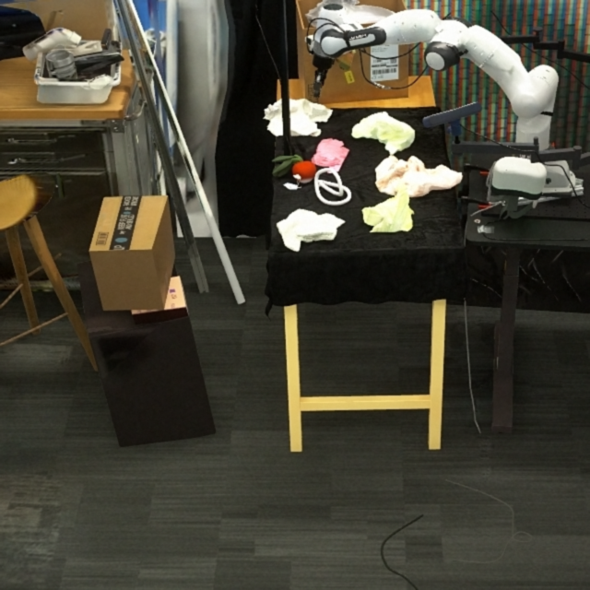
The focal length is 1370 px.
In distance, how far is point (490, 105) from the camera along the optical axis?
18.420 feet

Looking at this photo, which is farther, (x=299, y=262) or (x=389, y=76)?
(x=389, y=76)

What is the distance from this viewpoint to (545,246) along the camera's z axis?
442.1cm

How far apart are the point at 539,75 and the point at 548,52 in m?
1.095

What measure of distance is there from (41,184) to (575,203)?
1857 mm

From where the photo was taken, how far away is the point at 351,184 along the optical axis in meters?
4.607

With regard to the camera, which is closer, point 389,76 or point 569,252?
point 389,76

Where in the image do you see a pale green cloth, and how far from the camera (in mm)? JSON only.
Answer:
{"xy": [403, 136], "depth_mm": 4785}

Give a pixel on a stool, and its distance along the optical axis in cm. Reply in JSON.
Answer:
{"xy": [23, 192], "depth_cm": 484.0}

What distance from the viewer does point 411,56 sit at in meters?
5.487

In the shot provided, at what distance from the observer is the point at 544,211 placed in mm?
4556

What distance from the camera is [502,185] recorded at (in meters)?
4.418

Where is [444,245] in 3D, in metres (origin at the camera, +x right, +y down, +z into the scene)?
(0.468, -0.154, 4.284)

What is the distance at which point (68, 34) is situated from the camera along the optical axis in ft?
16.677

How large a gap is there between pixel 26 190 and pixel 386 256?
1.380 m

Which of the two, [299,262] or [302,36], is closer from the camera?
[299,262]

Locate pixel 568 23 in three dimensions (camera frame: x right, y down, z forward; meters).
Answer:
(1.080, -1.073, 5.416)

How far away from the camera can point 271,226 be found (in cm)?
441.5

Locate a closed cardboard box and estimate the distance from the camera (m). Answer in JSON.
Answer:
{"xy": [144, 235], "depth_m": 4.529}

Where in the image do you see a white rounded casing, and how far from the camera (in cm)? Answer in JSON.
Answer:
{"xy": [525, 183], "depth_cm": 439.3}

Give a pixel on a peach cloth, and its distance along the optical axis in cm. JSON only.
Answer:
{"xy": [417, 177], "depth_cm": 451.4}

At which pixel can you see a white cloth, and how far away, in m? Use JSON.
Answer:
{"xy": [288, 228], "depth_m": 4.330}

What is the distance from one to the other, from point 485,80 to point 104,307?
1.931 meters
